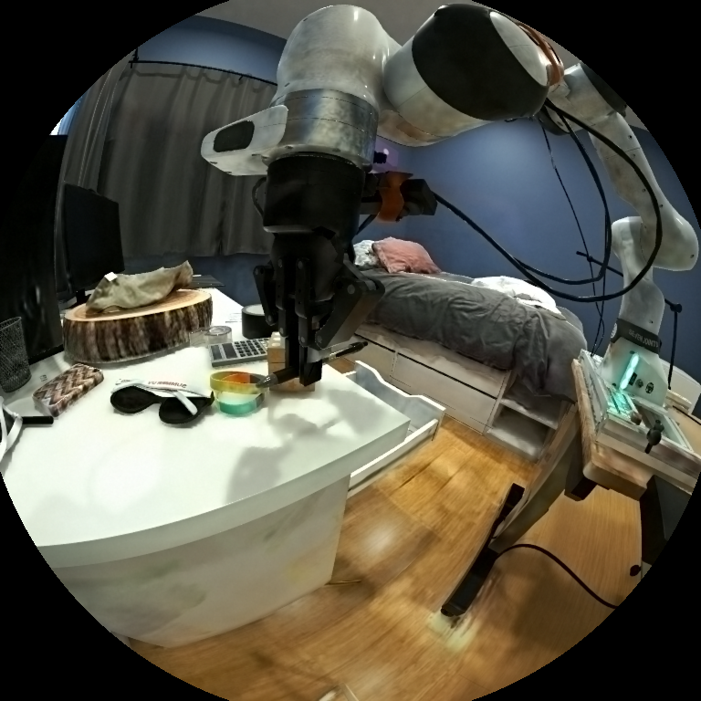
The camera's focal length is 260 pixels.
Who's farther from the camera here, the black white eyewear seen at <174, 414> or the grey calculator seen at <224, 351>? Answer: grey calculator
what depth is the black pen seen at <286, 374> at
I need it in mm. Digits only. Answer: 206
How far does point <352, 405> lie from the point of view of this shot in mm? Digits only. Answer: 286
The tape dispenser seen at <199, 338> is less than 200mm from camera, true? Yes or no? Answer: No
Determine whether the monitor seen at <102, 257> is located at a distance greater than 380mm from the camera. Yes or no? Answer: Yes
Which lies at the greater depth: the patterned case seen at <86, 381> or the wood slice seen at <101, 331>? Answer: wood slice
